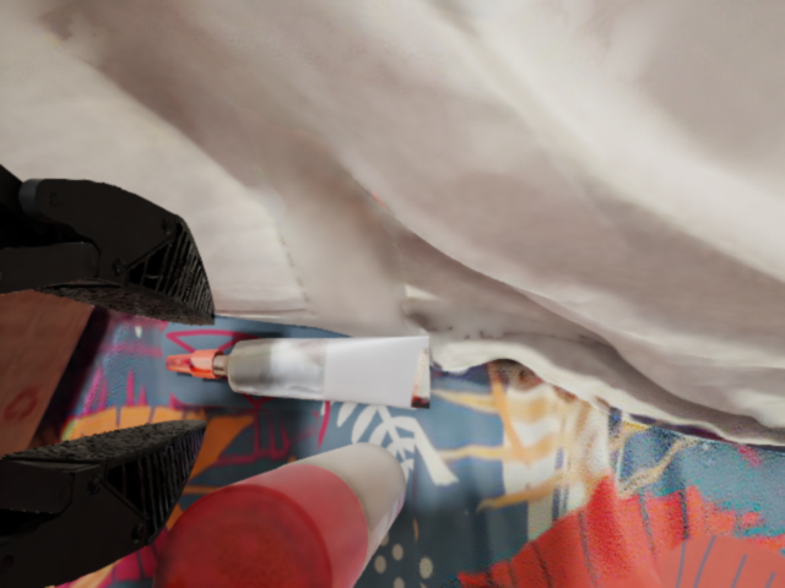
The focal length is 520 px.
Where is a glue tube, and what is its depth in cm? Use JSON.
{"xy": [400, 382], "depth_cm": 23.3}
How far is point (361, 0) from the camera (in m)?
0.10
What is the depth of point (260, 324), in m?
0.26
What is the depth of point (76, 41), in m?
0.15
